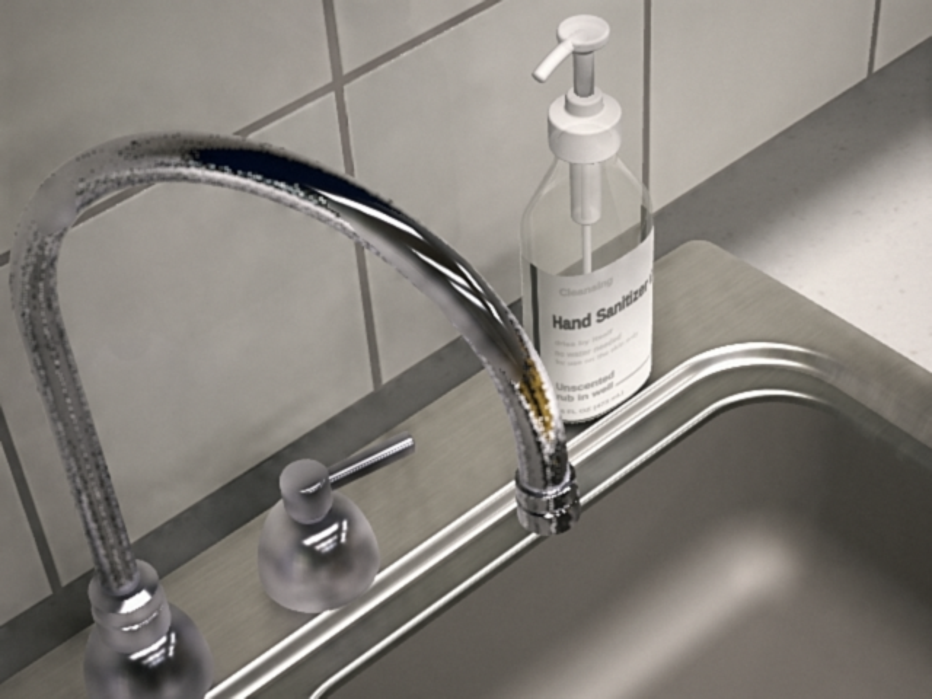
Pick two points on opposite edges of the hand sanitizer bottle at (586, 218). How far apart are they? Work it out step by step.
Physical size ≈ 6.6 cm
Edge pixels: (521, 218), (653, 218)
Size in pixels = 653 - 521 = 132 px
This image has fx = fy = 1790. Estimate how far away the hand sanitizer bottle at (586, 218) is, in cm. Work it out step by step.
Depth = focal length × physical size / size in pixels = 1790 × 6.6 / 132 = 89.5 cm
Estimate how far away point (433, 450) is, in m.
0.930
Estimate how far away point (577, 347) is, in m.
0.896
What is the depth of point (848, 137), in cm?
111.0
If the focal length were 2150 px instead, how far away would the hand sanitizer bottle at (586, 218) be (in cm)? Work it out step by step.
Depth = focal length × physical size / size in pixels = 2150 × 6.6 / 132 = 107.5 cm
